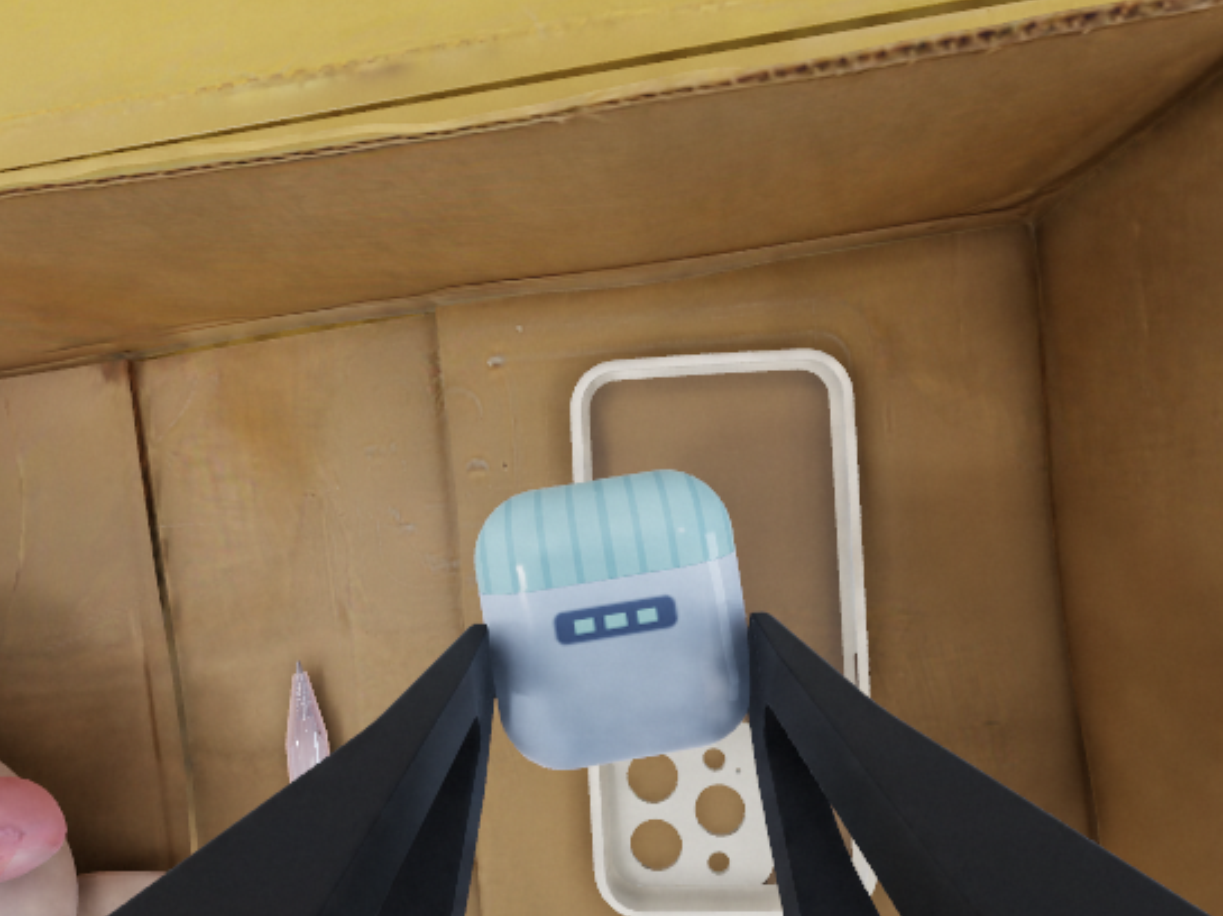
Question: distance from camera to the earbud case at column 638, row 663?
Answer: 105 mm, roughly.

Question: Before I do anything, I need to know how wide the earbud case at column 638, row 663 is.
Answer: Probably around 41 mm.

